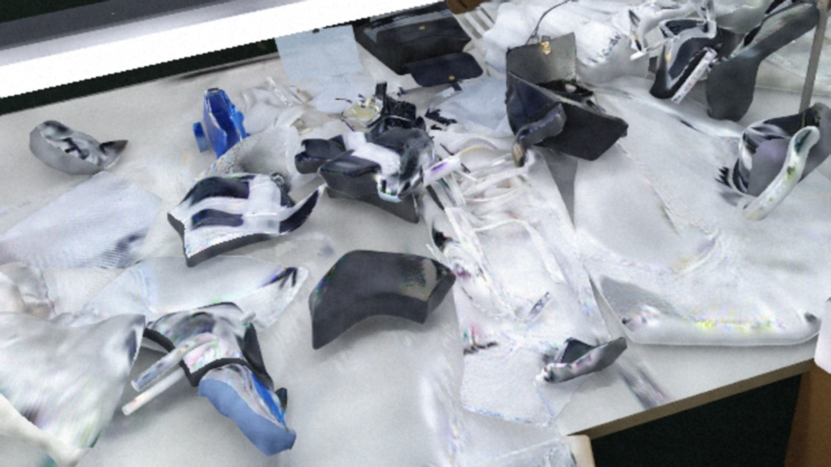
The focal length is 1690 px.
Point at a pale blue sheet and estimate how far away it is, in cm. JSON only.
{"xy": [300, 51], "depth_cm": 441.9}
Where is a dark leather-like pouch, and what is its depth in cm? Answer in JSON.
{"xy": [573, 130], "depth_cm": 398.0}
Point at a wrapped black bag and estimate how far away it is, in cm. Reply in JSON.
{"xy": [396, 165], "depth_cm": 383.3}
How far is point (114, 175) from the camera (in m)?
4.085
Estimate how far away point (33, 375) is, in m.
3.251
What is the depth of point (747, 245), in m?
3.809
